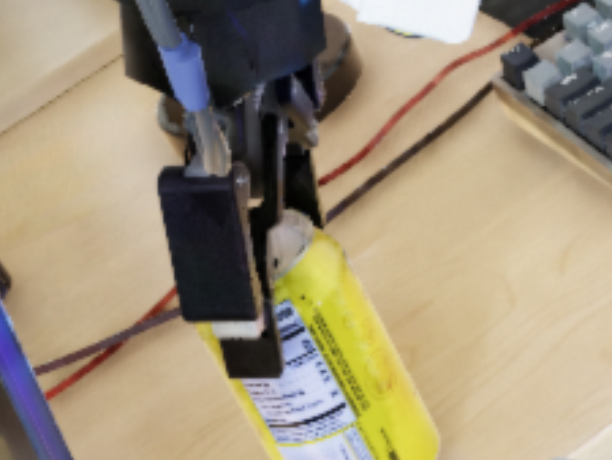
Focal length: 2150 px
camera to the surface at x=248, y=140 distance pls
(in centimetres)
75.9cm.

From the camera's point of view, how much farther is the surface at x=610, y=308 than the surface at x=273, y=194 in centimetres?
15.1cm.

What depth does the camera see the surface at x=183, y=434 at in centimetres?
98.4cm.

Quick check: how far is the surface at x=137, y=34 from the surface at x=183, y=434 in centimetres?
28.3cm.

